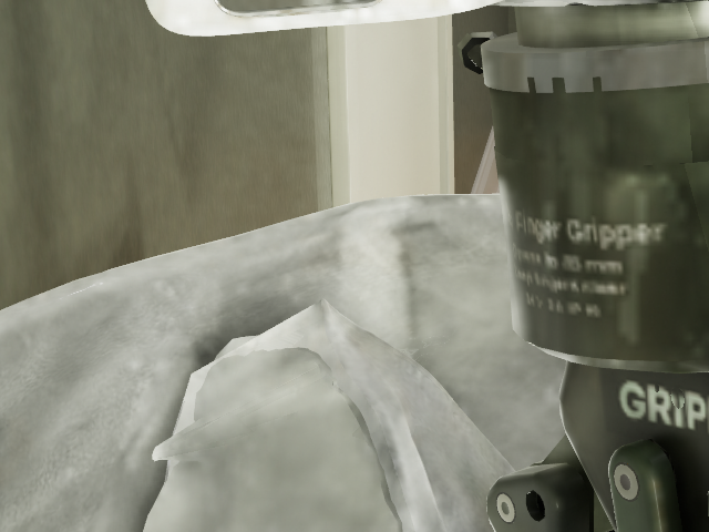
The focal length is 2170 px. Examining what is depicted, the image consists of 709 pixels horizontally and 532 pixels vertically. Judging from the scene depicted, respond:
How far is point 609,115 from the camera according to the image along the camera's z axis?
32.0 cm

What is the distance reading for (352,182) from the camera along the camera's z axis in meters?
2.093

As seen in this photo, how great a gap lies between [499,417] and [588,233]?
0.601ft

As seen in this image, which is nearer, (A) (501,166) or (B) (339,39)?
(A) (501,166)

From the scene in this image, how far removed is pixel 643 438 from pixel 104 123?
0.935 m

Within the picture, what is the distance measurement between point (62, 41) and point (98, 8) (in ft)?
0.245

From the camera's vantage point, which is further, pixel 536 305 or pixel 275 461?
pixel 275 461

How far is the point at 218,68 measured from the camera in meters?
1.580

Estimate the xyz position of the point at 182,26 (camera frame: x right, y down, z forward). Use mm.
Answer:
(-27, -37, 334)

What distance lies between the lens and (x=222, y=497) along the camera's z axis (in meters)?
0.452

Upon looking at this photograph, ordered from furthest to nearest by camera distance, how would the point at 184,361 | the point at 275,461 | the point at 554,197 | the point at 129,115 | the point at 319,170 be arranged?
the point at 319,170, the point at 129,115, the point at 184,361, the point at 275,461, the point at 554,197

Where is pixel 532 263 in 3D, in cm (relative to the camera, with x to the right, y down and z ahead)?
(2.8, 0.0, 34.0)

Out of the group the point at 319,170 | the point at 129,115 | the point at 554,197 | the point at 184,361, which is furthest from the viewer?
the point at 319,170

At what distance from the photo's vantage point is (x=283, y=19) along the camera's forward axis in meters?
0.330

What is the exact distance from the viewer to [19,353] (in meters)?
0.449

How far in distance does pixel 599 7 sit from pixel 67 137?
2.945 ft

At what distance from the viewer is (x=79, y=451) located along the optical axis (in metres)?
0.461

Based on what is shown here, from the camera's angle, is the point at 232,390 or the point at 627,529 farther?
the point at 232,390

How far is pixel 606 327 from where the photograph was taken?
0.329 m

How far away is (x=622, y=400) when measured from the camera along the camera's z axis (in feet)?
1.216

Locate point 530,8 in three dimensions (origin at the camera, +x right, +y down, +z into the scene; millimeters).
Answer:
(27, -40, 337)

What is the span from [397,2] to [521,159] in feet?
0.109

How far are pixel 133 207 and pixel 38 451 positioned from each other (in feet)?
2.959
